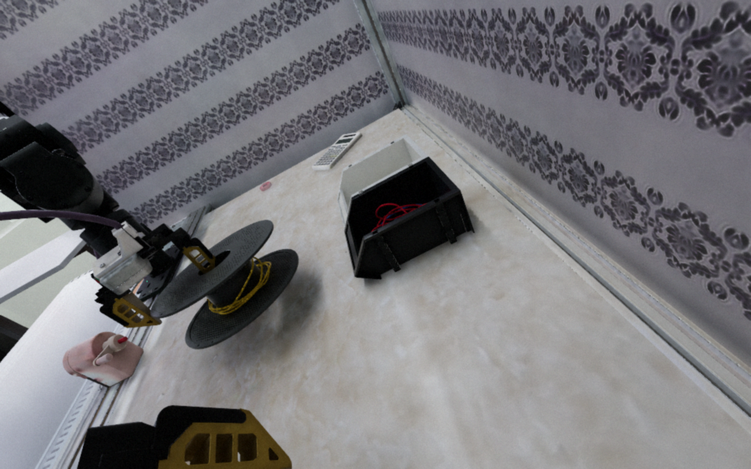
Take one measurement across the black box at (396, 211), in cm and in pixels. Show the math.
Physical size ≈ 13.3 cm
Edges: (381, 181), (418, 255)
Size in the image = sqrt((418 - 381)^2 + (255 - 181)^2) = 83 px
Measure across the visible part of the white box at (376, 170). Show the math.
Physical size ≈ 18.4 cm
Edges: (338, 203), (412, 139)
Size in the image = sqrt((412 - 338)^2 + (203 - 139)^2) = 98 px
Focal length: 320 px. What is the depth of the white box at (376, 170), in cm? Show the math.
Depth = focal length * physical size / size in the image = 320 * 18.4 / 98 = 60.1 cm
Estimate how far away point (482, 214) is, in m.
0.472
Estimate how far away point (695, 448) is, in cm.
21.8
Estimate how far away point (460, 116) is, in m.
0.613
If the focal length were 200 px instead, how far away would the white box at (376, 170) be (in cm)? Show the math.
Depth = focal length * physical size / size in the image = 200 * 18.4 / 98 = 37.6 cm
